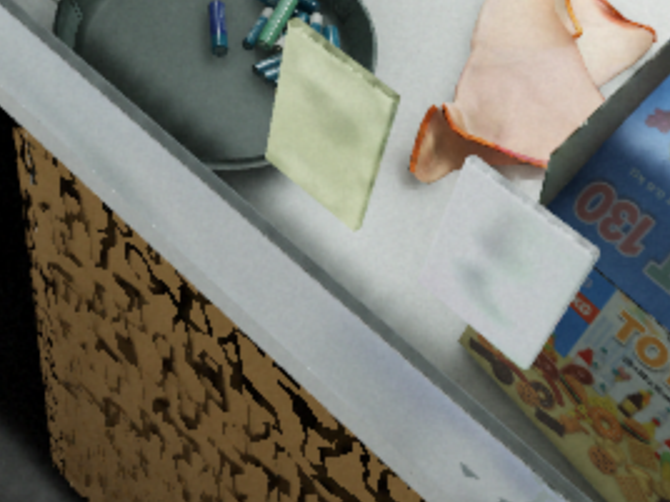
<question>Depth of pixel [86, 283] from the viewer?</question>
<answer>1022 millimetres.</answer>
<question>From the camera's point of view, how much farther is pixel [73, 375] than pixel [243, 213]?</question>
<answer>508 millimetres.</answer>
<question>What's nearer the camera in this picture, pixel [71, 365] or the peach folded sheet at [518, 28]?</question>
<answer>The peach folded sheet at [518, 28].</answer>
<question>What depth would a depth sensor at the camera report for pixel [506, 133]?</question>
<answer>928 millimetres.</answer>
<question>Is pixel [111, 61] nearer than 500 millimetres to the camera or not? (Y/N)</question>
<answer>N.</answer>
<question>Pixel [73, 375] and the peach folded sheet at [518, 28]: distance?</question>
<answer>601 millimetres.</answer>
